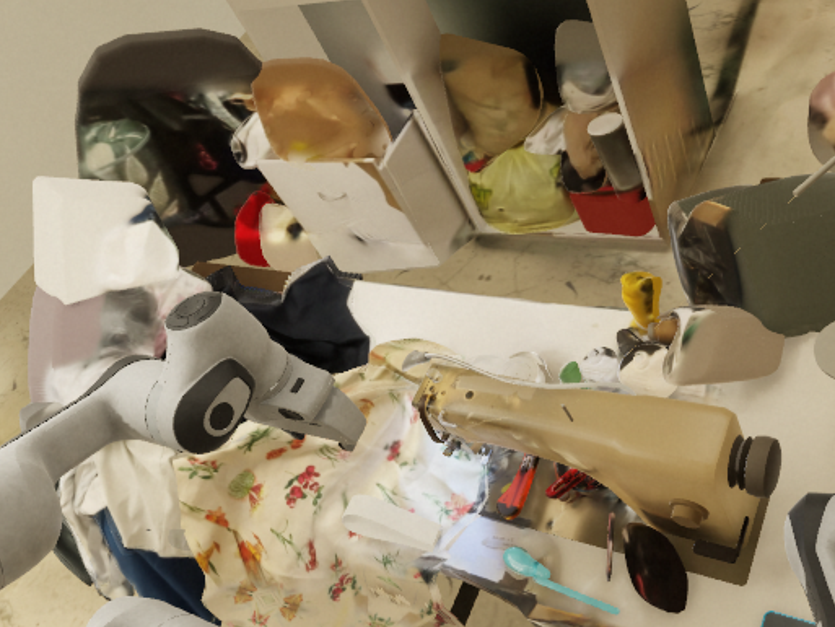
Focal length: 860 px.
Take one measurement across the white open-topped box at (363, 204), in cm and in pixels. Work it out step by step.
Physical span ≈ 53.0 cm
Edges: (306, 234), (444, 163)
Span in pixels = sqrt((444 - 306)^2 + (234 - 163)^2) = 155 px
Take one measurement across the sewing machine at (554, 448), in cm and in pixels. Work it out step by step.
Physical span ≈ 51.8 cm
Edges: (415, 410), (767, 506)
Span in pixels = sqrt((767 - 415)^2 + (506 - 410)^2) = 365 px
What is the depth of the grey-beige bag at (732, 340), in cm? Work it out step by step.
Physical span ≈ 17.8 cm
Edges: (669, 348), (784, 335)
Span in pixels = sqrt((784 - 669)^2 + (348 - 335)^2) = 116 px
Distance from the camera = focal length * physical span / span in pixels = 860 * 17.8 / 116 = 132.0 cm
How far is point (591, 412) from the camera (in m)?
1.134
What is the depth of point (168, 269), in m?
1.593
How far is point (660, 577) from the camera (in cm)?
116.4
